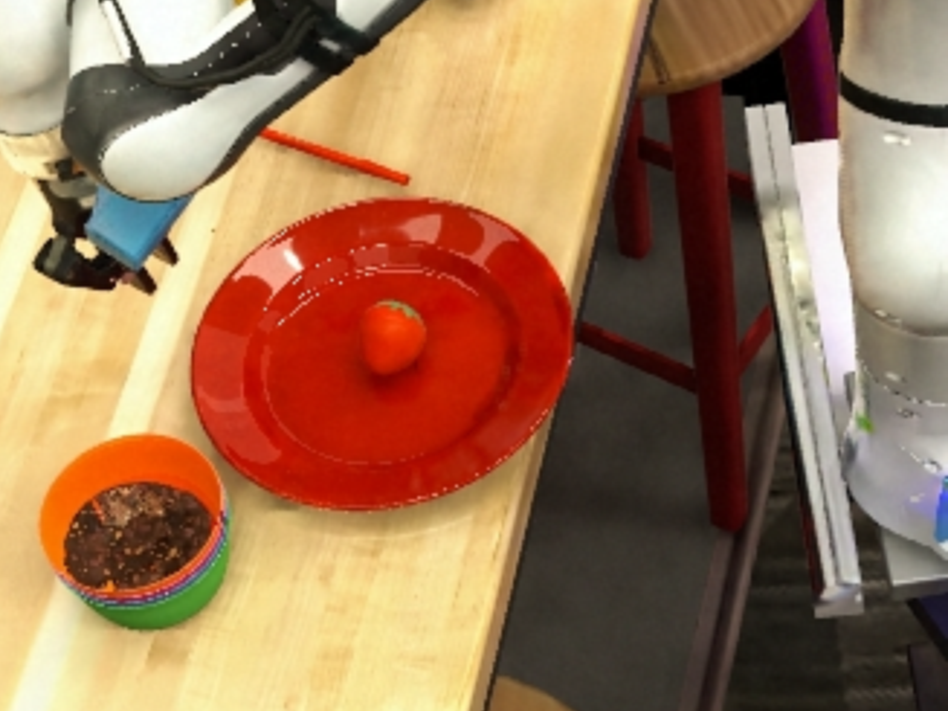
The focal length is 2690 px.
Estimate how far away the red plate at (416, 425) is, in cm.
182.2
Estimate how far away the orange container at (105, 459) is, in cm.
172.9
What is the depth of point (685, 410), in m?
2.920
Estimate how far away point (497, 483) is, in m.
1.739
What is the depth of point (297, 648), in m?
1.692
